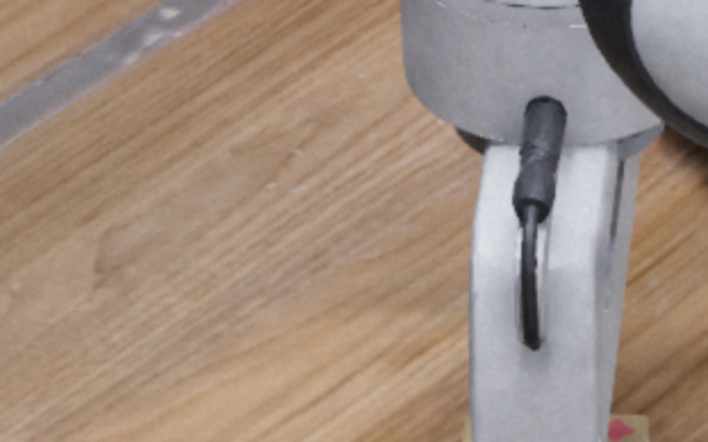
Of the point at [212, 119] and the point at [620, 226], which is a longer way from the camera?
The point at [212, 119].
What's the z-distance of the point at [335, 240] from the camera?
1.56 m.
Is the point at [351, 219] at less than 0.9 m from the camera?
No.
